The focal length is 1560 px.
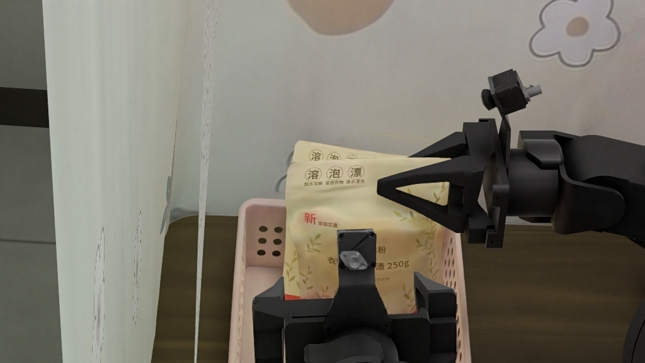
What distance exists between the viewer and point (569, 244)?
161.2 cm

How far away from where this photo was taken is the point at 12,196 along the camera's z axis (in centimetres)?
266.0

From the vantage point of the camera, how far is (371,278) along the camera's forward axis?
107.1 cm

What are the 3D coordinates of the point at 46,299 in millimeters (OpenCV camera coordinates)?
(-441, 188, 2495)

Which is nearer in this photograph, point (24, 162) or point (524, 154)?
point (524, 154)

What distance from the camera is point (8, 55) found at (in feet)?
8.851

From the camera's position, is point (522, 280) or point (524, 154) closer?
point (524, 154)

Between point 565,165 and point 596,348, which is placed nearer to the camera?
point 565,165

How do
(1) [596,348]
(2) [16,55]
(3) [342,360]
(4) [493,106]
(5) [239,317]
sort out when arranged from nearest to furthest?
(3) [342,360] < (4) [493,106] < (5) [239,317] < (1) [596,348] < (2) [16,55]

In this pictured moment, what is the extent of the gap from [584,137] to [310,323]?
1.132ft

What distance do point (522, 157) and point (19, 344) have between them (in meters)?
1.331

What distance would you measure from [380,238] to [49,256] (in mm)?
1354

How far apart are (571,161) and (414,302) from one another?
188 millimetres

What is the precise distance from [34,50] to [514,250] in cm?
132.5

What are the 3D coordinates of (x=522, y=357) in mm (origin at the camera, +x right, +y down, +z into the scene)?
(191, 168, 1493)

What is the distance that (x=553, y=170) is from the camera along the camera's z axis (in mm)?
1277

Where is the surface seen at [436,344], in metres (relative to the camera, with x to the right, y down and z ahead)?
(0.082, 0.118, 1.128)

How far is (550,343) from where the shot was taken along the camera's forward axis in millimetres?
1509

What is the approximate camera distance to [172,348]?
1.468 metres

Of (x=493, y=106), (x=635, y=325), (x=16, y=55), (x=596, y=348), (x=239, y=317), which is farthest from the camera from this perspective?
(x=16, y=55)

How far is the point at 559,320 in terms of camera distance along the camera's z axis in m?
1.532

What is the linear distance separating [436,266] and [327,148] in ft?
0.669

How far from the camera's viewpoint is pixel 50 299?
2.495 m
